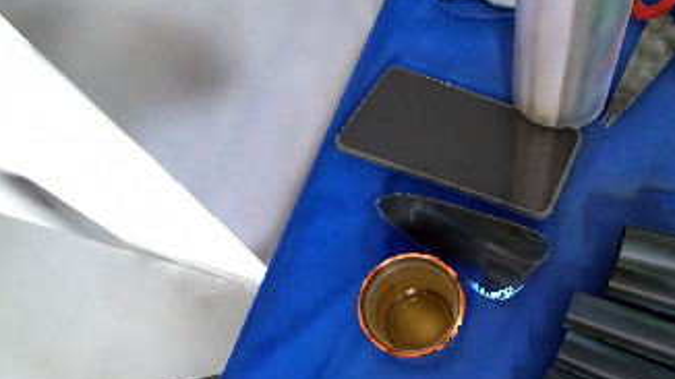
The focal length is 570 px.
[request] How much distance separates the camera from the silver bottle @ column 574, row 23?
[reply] 31.3 centimeters
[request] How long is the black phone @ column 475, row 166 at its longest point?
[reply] 16.5 centimeters
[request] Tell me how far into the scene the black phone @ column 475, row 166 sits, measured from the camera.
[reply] 40.4 centimeters
